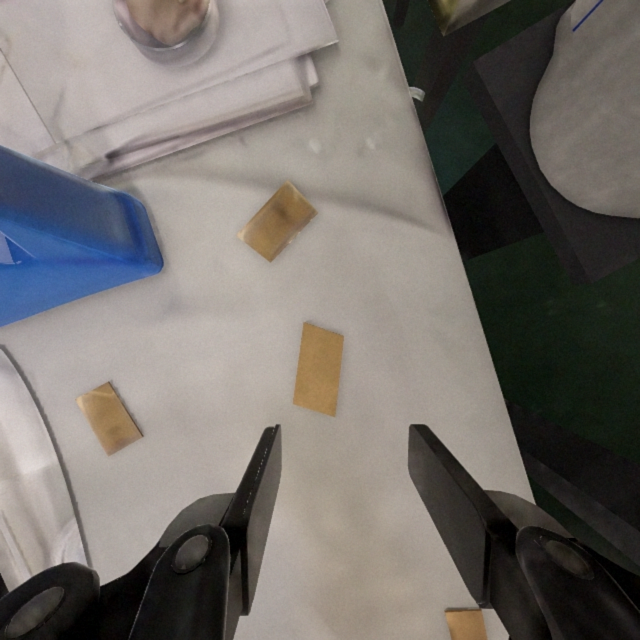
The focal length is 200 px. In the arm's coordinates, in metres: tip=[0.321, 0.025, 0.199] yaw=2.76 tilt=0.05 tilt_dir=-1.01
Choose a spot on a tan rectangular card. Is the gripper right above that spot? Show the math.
Tan rectangular card: at (321, 352)
Going straight down, the gripper lands at: (335, 371)
Error right in the image ~ -0.012 m
Error up in the image ~ 0.018 m
Image right, in the arm's axes = (cos(yaw), sin(yaw)) = (cos(2.76), sin(2.76)) = (-0.928, 0.372)
Image up, in the arm's axes = (-sin(yaw), cos(yaw)) = (-0.372, -0.928)
Move = error right * image right + error up * image up = -0.012 * (-0.928, 0.372) + 0.018 * (-0.372, -0.928) = (0.004, -0.021) m
Goal = tip + move = (0.321, 0.025) + (0.004, -0.021) = (0.325, 0.004) m
Length of the move = sqrt(0.004**2 + (-0.021)**2) = 0.021 m
Lined up (within 0.02 m)? 0.021 >= 0.02, so no
